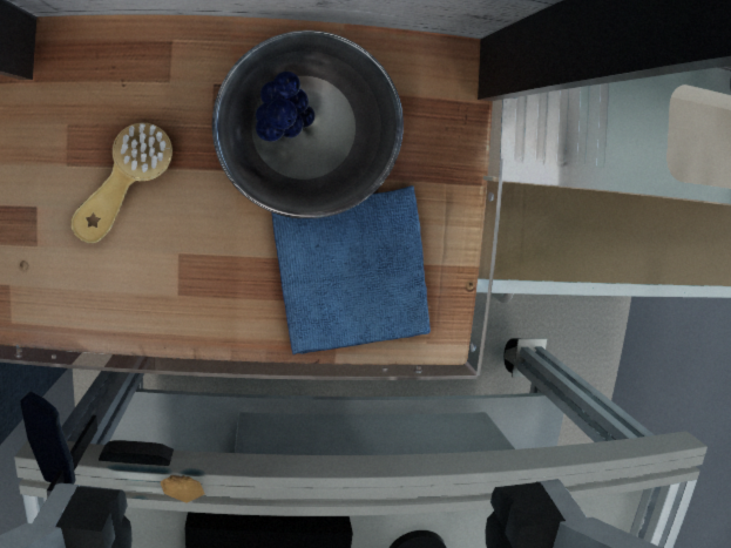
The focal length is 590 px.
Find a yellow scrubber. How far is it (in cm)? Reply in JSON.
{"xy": [150, 156], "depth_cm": 38.6}
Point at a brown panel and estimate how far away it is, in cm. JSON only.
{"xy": [506, 290], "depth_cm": 50.7}
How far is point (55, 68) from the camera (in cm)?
38.8
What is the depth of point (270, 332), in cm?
42.5
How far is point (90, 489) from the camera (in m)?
0.11
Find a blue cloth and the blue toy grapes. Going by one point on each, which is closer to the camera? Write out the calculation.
Blue cloth: at (370, 295), depth ≈ 41.5 cm
Blue toy grapes: at (291, 103), depth ≈ 36.8 cm
Depths: 36.8 < 41.5
Closer to the camera: blue toy grapes
